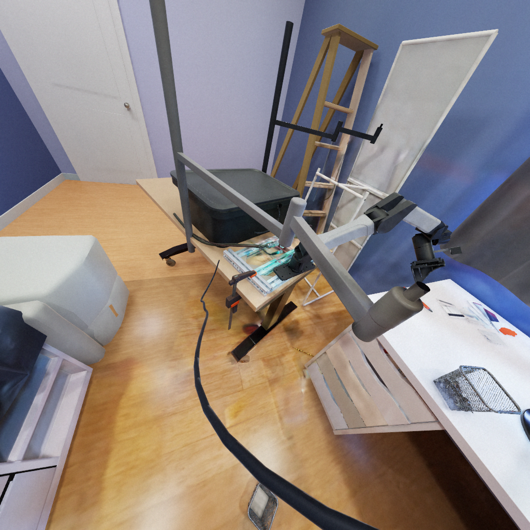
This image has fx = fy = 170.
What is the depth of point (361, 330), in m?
0.171
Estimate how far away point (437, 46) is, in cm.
72.4
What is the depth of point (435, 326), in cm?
68.6
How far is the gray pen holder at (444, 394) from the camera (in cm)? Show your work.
Physical size ≈ 11.4 cm
Edges: (475, 411), (479, 367)
Size in the image = √((479 − 475)² + (411 − 367)²) = 44 px
Depth = focal length × physical size ÷ size in the image = 170 × 11.4 ÷ 44 = 44.0 cm
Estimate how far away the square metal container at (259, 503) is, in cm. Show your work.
Physical size ≈ 11.9 cm
Edges: (248, 502), (276, 512)
Size in the image = √((276 − 248)² + (512 − 502)²) = 30 px
Depth = focal length × physical size ÷ size in the image = 170 × 11.9 ÷ 30 = 67.4 cm
